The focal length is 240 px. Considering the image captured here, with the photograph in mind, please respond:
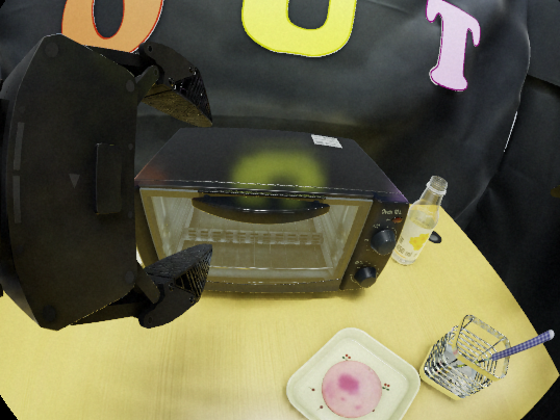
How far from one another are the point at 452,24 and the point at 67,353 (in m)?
1.167

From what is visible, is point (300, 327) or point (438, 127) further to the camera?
point (438, 127)

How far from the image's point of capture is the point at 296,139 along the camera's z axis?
40.4 centimetres

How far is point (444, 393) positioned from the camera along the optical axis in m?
0.226

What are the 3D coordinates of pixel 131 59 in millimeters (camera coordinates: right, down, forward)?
(-69, -67, 81)

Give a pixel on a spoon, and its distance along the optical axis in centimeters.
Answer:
[522, 347], 16.4 centimeters

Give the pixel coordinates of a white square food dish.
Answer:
[364, 351]

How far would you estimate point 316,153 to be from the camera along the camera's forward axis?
364 mm

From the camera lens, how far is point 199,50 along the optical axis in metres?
0.479

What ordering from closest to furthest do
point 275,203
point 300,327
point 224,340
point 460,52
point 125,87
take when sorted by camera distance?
point 125,87
point 275,203
point 224,340
point 300,327
point 460,52

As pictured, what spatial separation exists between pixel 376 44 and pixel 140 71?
2.161 feet

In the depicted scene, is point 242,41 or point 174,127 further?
point 174,127

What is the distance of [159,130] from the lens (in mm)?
584

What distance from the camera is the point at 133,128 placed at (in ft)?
0.239

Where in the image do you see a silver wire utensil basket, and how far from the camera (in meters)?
[468,374], 0.241 meters

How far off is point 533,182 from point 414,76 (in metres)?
0.672

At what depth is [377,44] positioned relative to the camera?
51.6cm

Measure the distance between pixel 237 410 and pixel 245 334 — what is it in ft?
0.380

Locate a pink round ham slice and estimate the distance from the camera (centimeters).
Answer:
(355, 388), 25.5 centimeters

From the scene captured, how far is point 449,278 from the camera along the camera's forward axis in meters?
0.434

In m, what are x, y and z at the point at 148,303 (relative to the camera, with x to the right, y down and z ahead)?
(-0.066, 0.047, 0.103)
